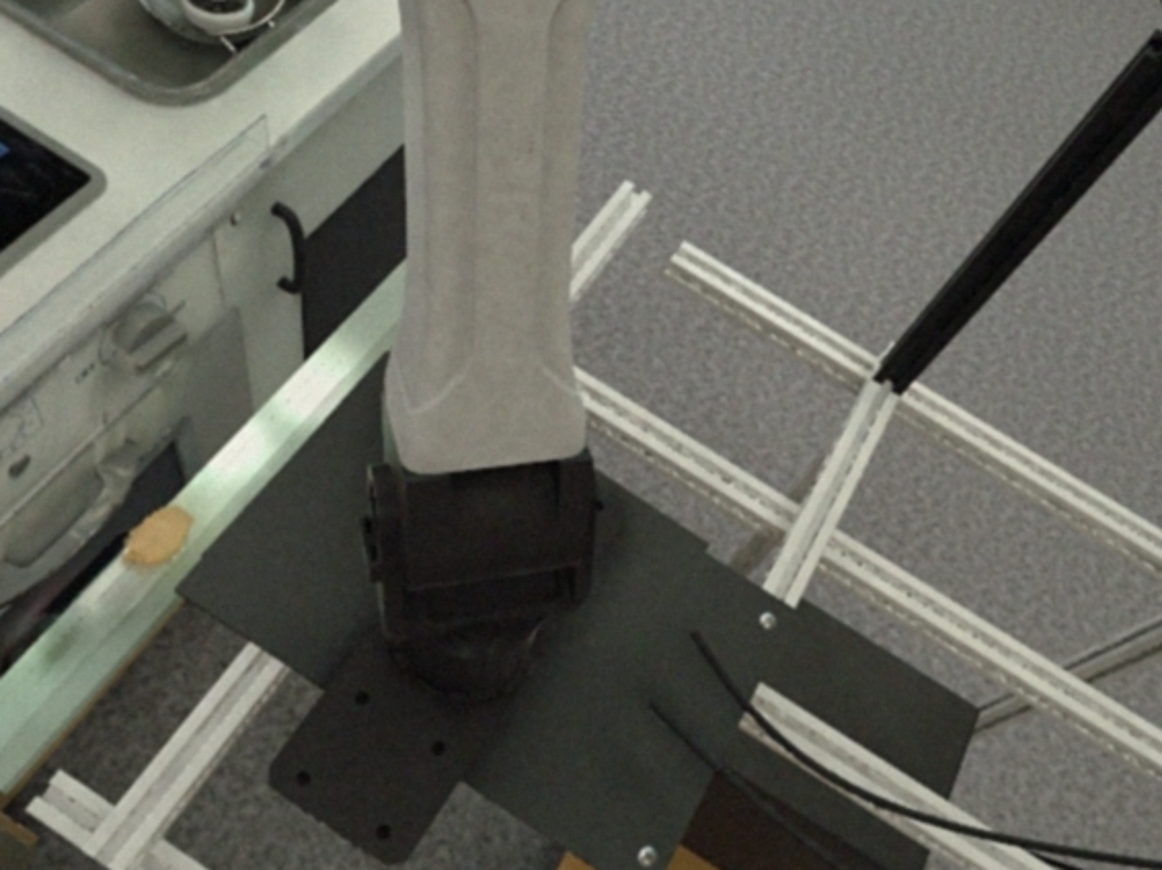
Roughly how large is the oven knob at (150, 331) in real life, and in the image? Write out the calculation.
True size: about 4.1 cm
Edges: (118, 364), (170, 313)
Size in pixels = sqrt((170 - 118)^2 + (364 - 313)^2) = 73 px
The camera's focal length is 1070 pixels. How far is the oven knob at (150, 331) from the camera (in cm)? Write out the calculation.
Distance = focal length * true size / size in pixels = 1070 * 4.1 / 73 = 60.1 cm
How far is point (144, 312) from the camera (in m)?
0.607
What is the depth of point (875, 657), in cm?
88.1
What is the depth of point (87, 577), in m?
0.487
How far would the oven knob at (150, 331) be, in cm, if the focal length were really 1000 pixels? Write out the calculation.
Distance = focal length * true size / size in pixels = 1000 * 4.1 / 73 = 56.2 cm
